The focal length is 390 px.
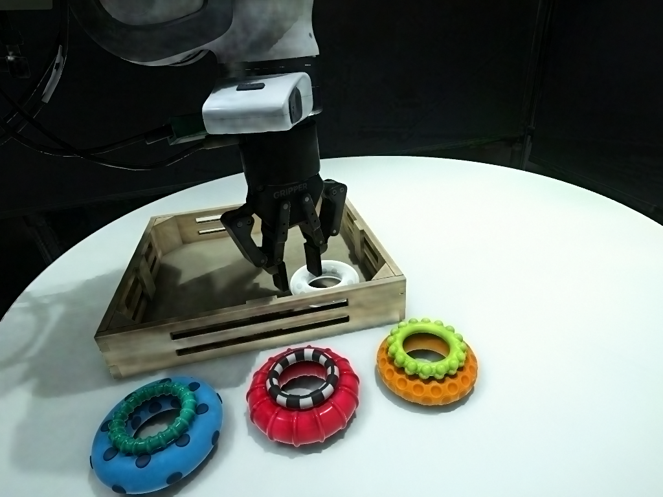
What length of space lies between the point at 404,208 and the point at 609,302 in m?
0.339

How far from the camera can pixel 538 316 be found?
0.413 m

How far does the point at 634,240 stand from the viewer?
535 millimetres

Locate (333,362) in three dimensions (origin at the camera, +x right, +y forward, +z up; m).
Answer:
(0.002, 0.328, -0.096)

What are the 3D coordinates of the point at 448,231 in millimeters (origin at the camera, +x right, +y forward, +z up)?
(179, 597, 25)

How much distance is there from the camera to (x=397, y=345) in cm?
34.2

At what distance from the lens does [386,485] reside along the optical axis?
27.2cm

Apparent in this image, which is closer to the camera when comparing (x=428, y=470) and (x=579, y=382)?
(x=428, y=470)

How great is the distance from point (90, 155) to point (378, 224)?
0.419 metres

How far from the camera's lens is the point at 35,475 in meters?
0.298

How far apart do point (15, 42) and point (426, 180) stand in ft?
2.553

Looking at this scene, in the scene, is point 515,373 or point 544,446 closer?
point 544,446

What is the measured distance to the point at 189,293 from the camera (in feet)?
1.629

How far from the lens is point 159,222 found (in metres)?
0.577

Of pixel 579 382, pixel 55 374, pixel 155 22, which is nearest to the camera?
pixel 155 22

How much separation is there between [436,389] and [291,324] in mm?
153

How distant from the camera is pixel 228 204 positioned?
2.523ft
